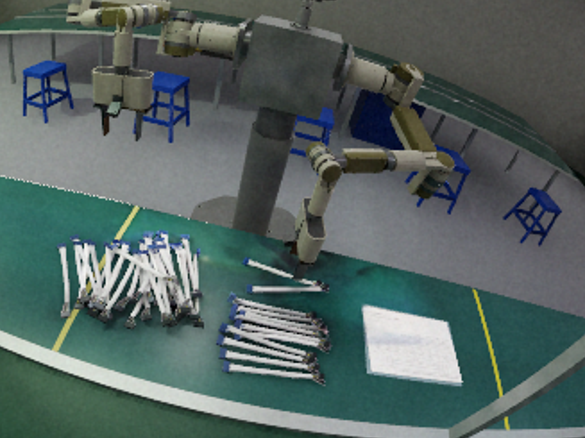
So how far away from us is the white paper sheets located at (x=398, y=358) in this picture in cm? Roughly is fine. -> 90 centimetres
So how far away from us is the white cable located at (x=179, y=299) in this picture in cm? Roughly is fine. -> 85 centimetres
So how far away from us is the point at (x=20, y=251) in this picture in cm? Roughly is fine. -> 84 centimetres
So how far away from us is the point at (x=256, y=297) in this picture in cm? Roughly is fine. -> 95 centimetres
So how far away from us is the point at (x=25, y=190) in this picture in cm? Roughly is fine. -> 102 centimetres
